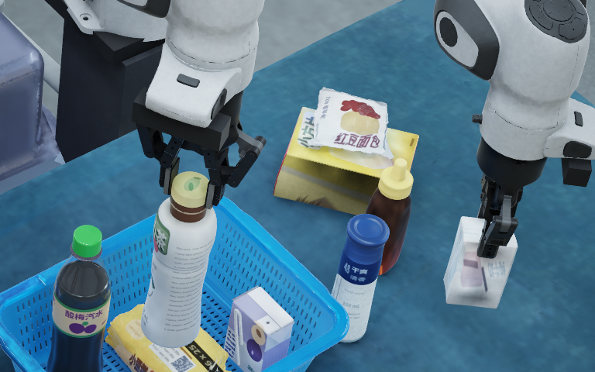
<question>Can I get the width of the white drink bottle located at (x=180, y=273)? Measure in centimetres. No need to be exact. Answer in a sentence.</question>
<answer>The estimated width of the white drink bottle located at (x=180, y=273) is 6 centimeters.</answer>
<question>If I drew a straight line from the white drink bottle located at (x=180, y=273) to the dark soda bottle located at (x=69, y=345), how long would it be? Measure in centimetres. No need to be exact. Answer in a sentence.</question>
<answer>The dark soda bottle located at (x=69, y=345) lies at a distance from the white drink bottle located at (x=180, y=273) of about 19 centimeters.</answer>
